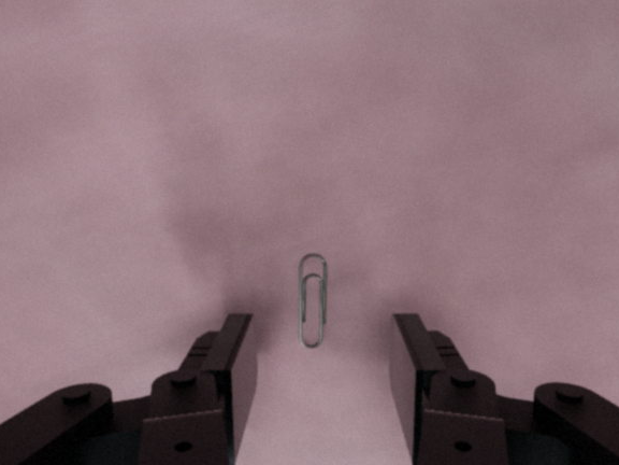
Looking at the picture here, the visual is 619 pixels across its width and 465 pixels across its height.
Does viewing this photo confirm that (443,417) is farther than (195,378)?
No

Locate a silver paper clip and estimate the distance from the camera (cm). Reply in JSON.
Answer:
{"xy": [322, 286], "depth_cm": 15.9}

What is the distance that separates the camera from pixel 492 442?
0.263ft

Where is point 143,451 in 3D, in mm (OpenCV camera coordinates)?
(-23, 31, 80)

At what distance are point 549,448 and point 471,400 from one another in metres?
0.02

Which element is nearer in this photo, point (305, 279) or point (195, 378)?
point (195, 378)

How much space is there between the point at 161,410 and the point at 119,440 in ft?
0.04

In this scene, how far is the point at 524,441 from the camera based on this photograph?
0.10 m

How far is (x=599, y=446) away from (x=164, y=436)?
2.65 inches

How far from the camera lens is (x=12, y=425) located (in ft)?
0.32

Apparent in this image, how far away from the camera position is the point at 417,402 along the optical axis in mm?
118

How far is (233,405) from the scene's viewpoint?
0.395 ft

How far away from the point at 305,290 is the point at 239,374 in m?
0.04

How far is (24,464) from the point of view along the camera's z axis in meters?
0.09

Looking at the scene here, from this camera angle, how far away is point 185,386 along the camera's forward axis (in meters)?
0.11

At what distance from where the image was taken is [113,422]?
10.6 cm

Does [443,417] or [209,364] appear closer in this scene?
[443,417]

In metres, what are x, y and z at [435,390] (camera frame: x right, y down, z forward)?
(0.024, 0.030, 0.106)
